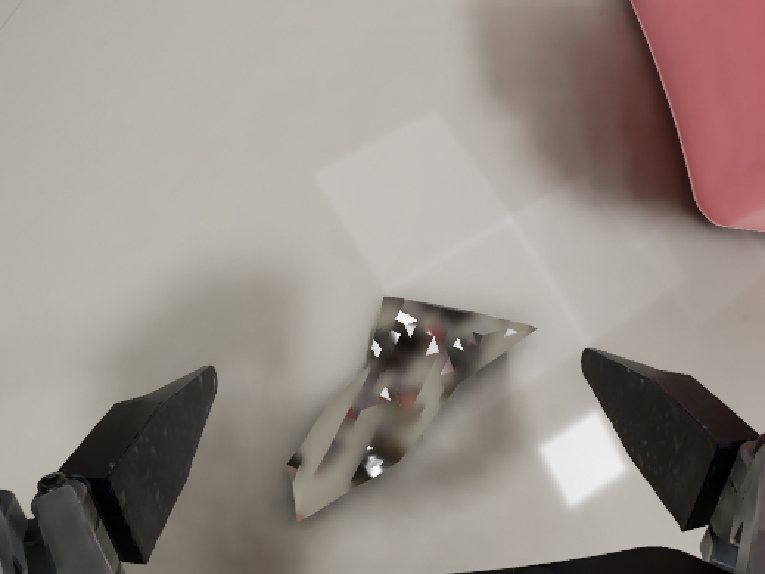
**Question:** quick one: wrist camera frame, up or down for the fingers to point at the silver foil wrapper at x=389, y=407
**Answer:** Down

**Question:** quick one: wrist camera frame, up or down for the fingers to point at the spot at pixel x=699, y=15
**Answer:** Up

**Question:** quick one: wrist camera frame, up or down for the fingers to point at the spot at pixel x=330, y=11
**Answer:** Up

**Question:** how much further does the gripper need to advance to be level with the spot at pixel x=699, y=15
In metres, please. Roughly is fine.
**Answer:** 0.04 m

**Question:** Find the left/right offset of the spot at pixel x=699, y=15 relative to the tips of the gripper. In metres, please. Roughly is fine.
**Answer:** Right by 0.12 m

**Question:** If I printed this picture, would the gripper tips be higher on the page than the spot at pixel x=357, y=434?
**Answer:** Yes

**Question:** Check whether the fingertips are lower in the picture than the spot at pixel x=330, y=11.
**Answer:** Yes

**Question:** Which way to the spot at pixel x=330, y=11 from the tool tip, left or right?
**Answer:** Left

